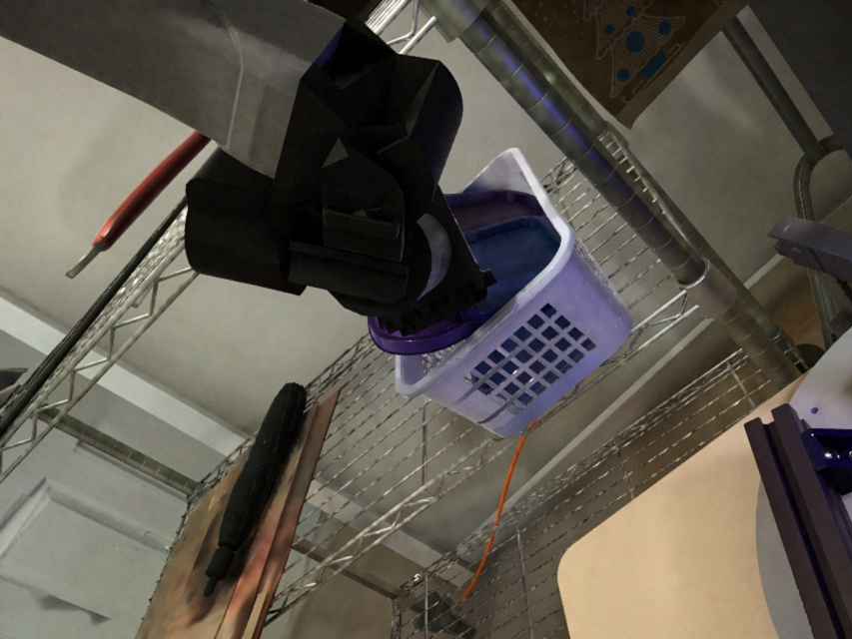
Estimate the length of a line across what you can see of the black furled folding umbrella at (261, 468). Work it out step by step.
True span: about 30.0 cm
Opposite edges: (203, 595), (299, 385)
Apparent span = sqrt((299 - 203)^2 + (595 - 385)^2) = 231 px
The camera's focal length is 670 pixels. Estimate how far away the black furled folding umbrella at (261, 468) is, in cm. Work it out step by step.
Distance = focal length * true span / apparent span = 670 * 30.0 / 231 = 87.0 cm
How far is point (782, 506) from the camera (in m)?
0.30
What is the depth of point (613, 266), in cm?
133.2
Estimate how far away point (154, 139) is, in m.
1.06
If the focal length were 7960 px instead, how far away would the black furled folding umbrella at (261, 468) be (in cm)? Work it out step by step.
Distance = focal length * true span / apparent span = 7960 * 30.0 / 231 = 1033.8 cm
